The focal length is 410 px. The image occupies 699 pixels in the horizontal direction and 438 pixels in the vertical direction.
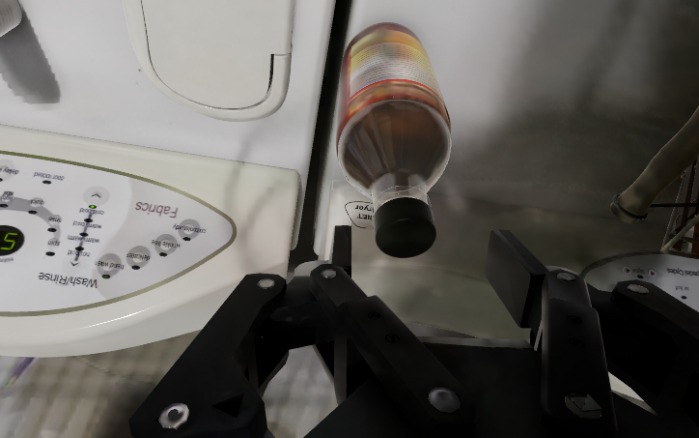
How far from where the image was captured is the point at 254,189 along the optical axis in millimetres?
379

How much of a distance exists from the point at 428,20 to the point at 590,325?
0.271m

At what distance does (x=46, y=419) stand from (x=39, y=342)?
32.7 cm

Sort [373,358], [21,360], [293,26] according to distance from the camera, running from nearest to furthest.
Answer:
[373,358], [293,26], [21,360]

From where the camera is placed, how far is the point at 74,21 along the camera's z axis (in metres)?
0.300

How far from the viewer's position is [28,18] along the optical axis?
0.299 m

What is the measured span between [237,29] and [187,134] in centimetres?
11.6

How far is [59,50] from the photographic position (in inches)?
12.40

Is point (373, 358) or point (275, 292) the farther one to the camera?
point (275, 292)

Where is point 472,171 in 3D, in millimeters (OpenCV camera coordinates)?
(121, -47, 403)

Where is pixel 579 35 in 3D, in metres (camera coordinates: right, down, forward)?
(0.175, -0.139, 0.312)

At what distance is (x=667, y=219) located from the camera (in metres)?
0.446

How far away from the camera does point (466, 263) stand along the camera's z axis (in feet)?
1.313

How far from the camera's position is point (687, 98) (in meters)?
0.347

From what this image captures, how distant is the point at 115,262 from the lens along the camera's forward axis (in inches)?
13.31

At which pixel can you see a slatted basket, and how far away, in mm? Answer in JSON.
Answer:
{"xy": [666, 164], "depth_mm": 257}

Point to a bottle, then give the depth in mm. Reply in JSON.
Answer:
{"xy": [377, 154], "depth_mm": 212}

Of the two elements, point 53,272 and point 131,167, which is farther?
point 131,167
